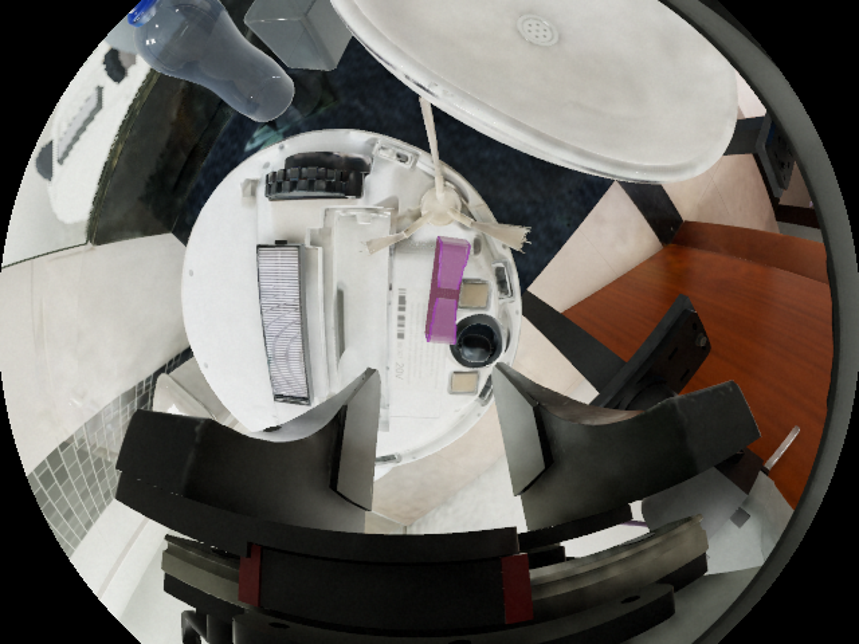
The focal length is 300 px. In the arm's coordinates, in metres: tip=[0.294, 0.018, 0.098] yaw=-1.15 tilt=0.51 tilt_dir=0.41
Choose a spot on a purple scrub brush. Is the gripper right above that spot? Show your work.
Purple scrub brush: at (440, 291)
Spot straight below the gripper: (429, 308)
Gap right in the image ≈ 0.010 m
Gap up in the image ≈ 0.013 m
Image right, in the arm's axes = (cos(yaw), sin(yaw)) = (cos(-1.15), sin(-1.15)) = (0.408, -0.913)
Image up, in the arm's axes = (-sin(yaw), cos(yaw)) = (0.913, 0.408)
Move = gap right × image right + gap up × image up = 0.010 × (0.408, -0.913) + 0.013 × (0.913, 0.408) = (0.016, -0.004) m
New position = tip + move = (0.294, 0.018) + (0.016, -0.004) = (0.310, 0.014) m
Distance to move = √(0.016² + (-0.004)²) = 0.016 m
Lined up (within 0.02 m)? 0.016 < 0.02, so yes
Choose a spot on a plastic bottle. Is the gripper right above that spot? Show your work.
Plastic bottle: at (224, 67)
Spot straight below the gripper: (429, 308)
Gap right in the image ≈ -0.146 m
Gap up in the image ≈ 0.212 m
Image right, in the arm's axes = (cos(yaw), sin(yaw)) = (cos(-1.15), sin(-1.15)) = (0.408, -0.913)
Image up, in the arm's axes = (-sin(yaw), cos(yaw)) = (0.913, 0.408)
Move = gap right × image right + gap up × image up = -0.146 × (0.408, -0.913) + 0.212 × (0.913, 0.408) = (0.134, 0.220) m
New position = tip + move = (0.294, 0.018) + (0.134, 0.220) = (0.428, 0.238) m
Distance to move = √(0.134² + 0.220²) = 0.258 m
Lined up (within 0.02 m)? 0.258 ≥ 0.02, so no
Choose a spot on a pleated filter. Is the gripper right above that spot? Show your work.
Pleated filter: at (295, 376)
Spot straight below the gripper: (429, 308)
Gap right in the image ≈ -0.123 m
Gap up in the image ≈ -0.058 m
Image right, in the arm's axes = (cos(yaw), sin(yaw)) = (cos(-1.15), sin(-1.15)) = (0.408, -0.913)
Image up, in the arm's axes = (-sin(yaw), cos(yaw)) = (0.913, 0.408)
Move = gap right × image right + gap up × image up = -0.123 × (0.408, -0.913) + (-0.058) × (0.913, 0.408) = (-0.103, 0.089) m
New position = tip + move = (0.294, 0.018) + (-0.103, 0.089) = (0.191, 0.107) m
Distance to move = √((-0.103)² + 0.089²) = 0.136 m
Lined up (within 0.02 m)? 0.136 ≥ 0.02, so no
